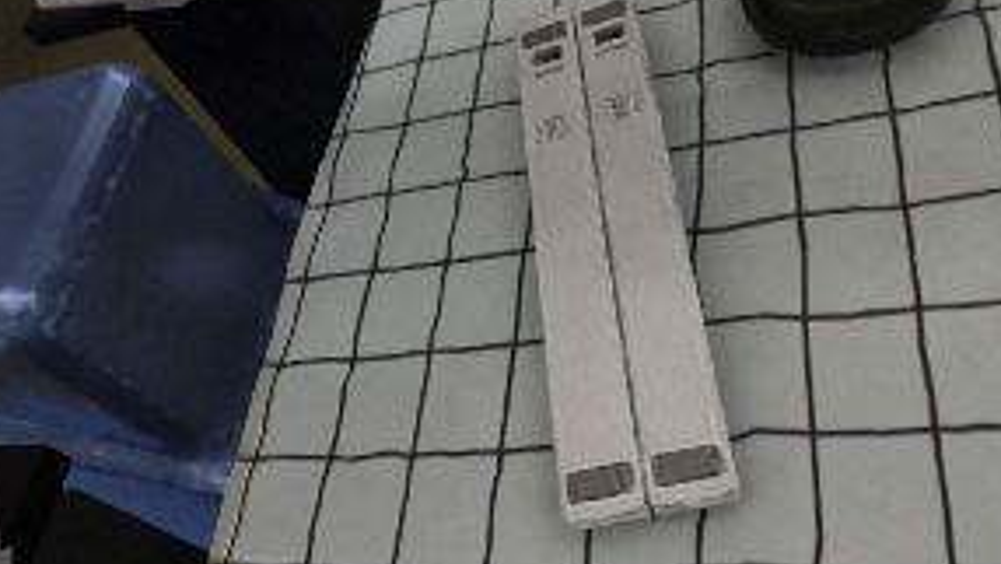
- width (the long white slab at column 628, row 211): 0.057 metres
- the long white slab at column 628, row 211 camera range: 0.325 metres
